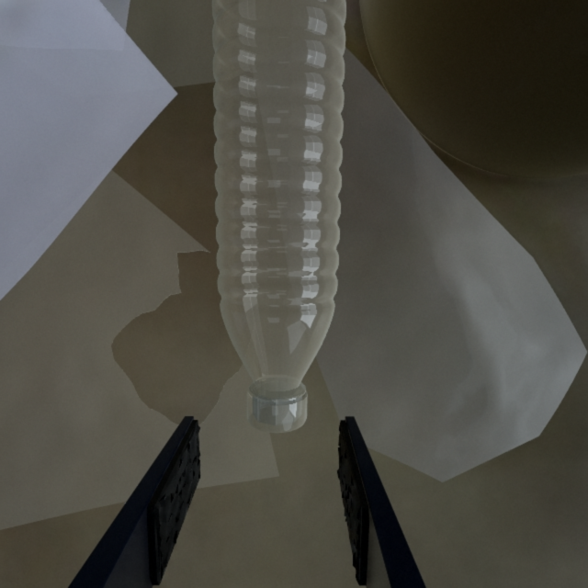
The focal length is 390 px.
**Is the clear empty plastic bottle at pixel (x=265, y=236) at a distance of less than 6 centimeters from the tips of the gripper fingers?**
No.

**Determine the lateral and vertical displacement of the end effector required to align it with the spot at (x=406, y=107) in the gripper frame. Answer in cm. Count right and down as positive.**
(6.7, -14.8)

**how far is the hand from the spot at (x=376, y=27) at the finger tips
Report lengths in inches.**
7.5

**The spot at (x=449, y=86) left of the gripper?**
No.

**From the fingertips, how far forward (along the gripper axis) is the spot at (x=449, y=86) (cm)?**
1.6

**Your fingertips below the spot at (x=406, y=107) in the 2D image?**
Yes.

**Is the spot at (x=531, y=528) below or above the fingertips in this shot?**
Below.

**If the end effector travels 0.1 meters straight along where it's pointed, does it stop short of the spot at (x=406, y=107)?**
No.

